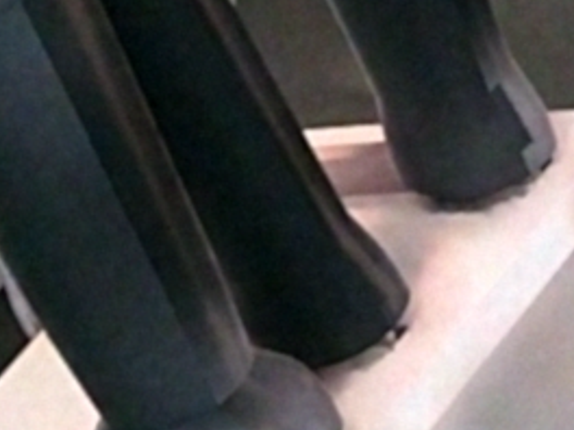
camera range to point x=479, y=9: 44.0 centimeters
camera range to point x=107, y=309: 40.8 centimeters
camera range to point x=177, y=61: 41.5 centimeters
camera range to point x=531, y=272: 43.6 centimeters
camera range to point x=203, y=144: 42.0 centimeters
